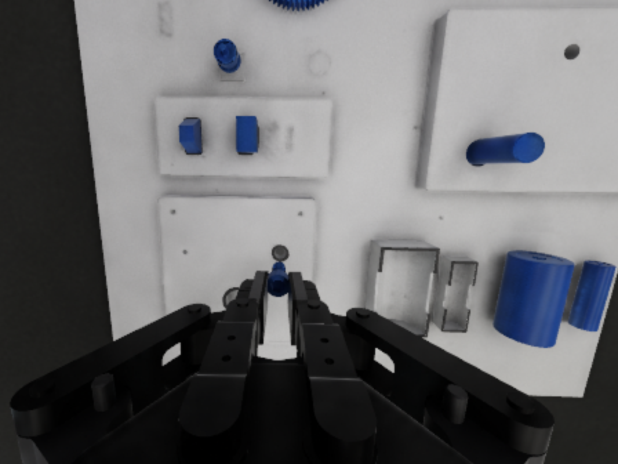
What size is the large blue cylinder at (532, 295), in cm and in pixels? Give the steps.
Actual size: about 6.3 cm
Endpoints: (523, 343), (541, 252)
Apparent size = sqrt((541 - 523)^2 + (343 - 252)^2) = 93 px
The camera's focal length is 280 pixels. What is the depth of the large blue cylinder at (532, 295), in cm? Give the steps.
Distance = focal length * actual size / apparent size = 280 * 6.3 / 93 = 19.0 cm
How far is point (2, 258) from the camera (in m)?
0.23
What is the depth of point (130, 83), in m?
0.19
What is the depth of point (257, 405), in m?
0.07
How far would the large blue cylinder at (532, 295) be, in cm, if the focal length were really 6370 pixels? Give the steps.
Distance = focal length * actual size / apparent size = 6370 * 6.3 / 93 = 431.5 cm
